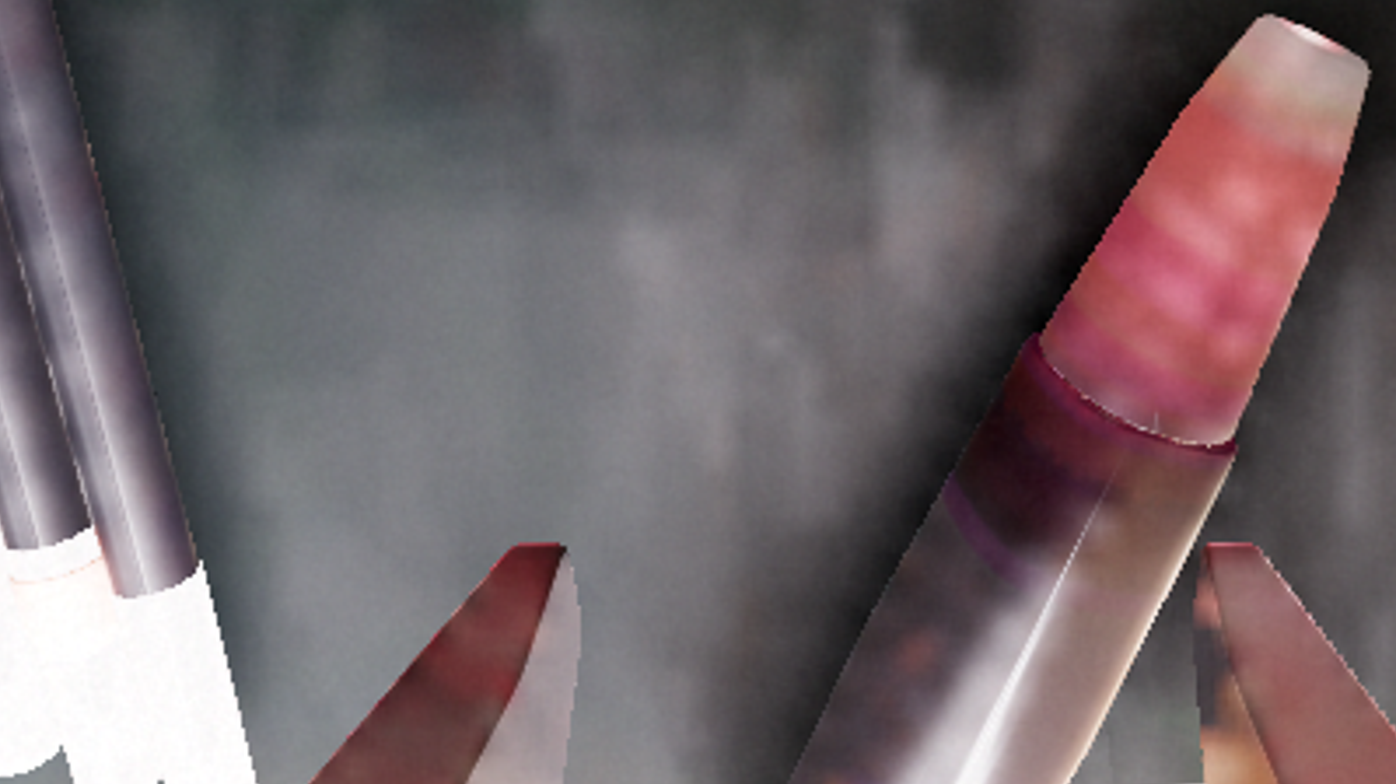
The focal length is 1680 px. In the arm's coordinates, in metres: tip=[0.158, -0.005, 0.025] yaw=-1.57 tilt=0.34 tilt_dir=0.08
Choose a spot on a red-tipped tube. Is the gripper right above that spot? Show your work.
Red-tipped tube: pixel (1047, 498)
Spot straight below the gripper: (910, 404)
Gap right in the picture ≈ 0.013 m
Gap up in the picture ≈ 0.000 m
Picture right, in the arm's axes = (cos(yaw), sin(yaw)) = (cos(-1.57), sin(-1.57)) = (0.001, -1.000)
Picture up, in the arm's axes = (-sin(yaw), cos(yaw)) = (1.000, 0.001)
Move = gap right × picture right + gap up × picture up = 0.013 × (0.001, -1.000) + 0.000 × (1.000, 0.001) = (0.000, -0.013) m
Goal = tip + move = (0.158, -0.005) + (0.000, -0.013) = (0.158, -0.018) m
Length of the move = √(0.000² + (-0.013)²) = 0.013 m
Lined up (within 0.02 m)? 0.013 < 0.02, so yes
